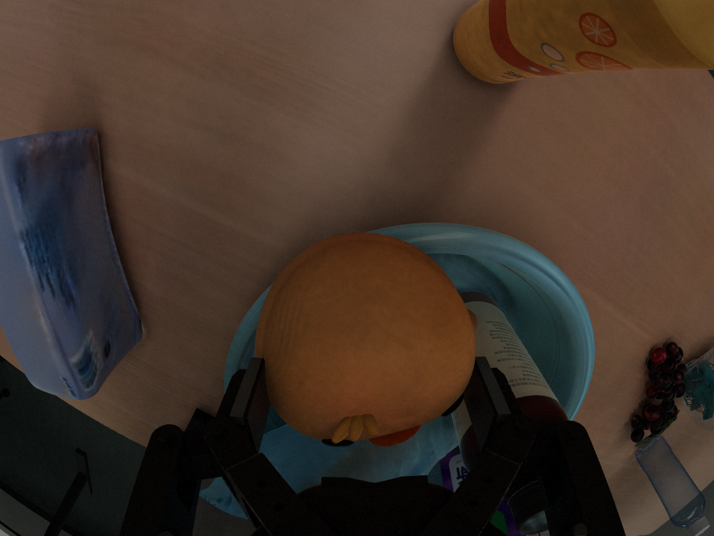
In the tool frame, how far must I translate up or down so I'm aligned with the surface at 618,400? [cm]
Down 19.5 centimeters.

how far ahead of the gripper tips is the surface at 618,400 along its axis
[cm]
13.7 centimeters.

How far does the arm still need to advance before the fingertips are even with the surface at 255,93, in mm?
137 millimeters.

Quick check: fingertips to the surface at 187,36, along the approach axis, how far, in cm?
13.7 centimeters.

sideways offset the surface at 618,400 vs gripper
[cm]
Right 32.4 centimeters.

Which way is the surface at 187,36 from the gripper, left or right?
Left.

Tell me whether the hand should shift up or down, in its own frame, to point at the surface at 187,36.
Up.

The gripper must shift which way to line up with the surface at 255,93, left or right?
Left.

